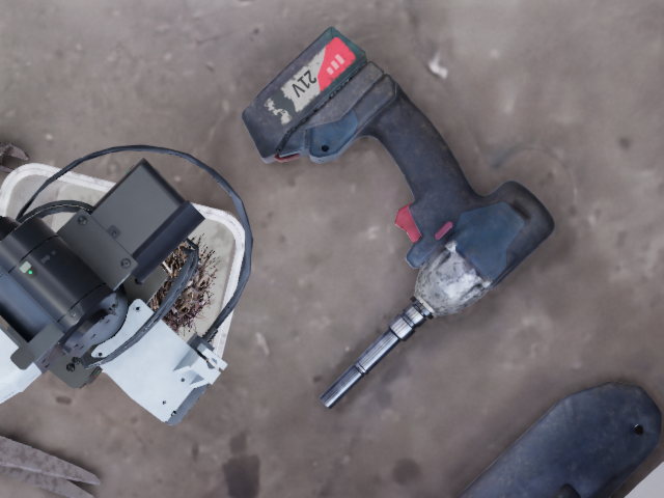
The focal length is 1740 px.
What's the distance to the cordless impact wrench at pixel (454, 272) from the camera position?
Around 1.37 m

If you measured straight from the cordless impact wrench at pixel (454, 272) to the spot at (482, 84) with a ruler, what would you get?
Around 0.17 m

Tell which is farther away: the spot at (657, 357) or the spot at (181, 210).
The spot at (657, 357)

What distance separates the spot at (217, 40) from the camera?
Around 1.45 m

